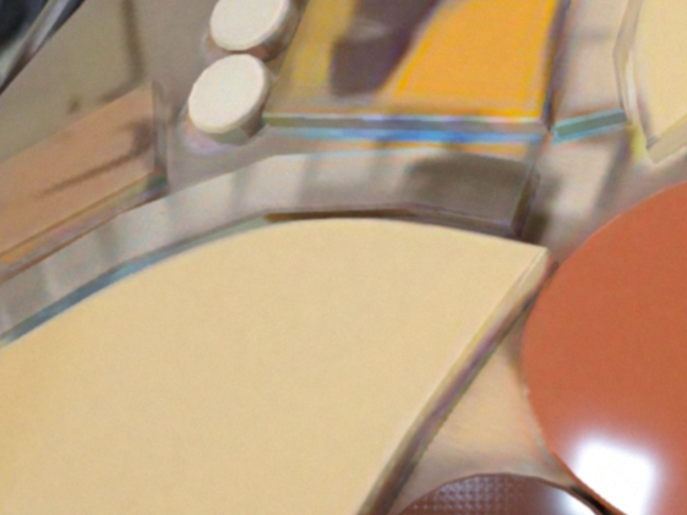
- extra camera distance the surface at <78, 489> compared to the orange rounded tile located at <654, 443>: 1.2in
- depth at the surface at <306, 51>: 6.3in
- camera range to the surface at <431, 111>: 5.7in
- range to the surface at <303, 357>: 5.4in
